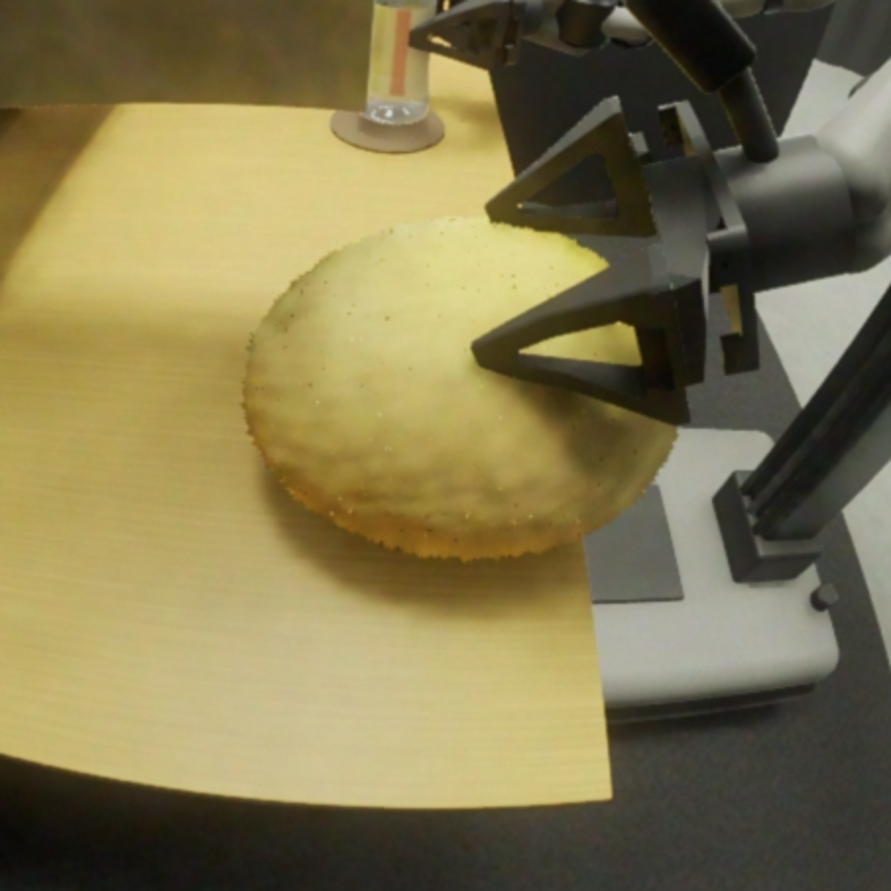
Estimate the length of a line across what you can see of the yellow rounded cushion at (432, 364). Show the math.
Physical size: about 15.1 cm
Opposite edges: (376, 234), (515, 556)
Size in the image = sqrt((515 - 376)^2 + (556 - 234)^2) = 351 px
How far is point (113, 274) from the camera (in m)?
0.43
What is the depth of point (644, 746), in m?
0.91
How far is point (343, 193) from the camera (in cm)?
51.2
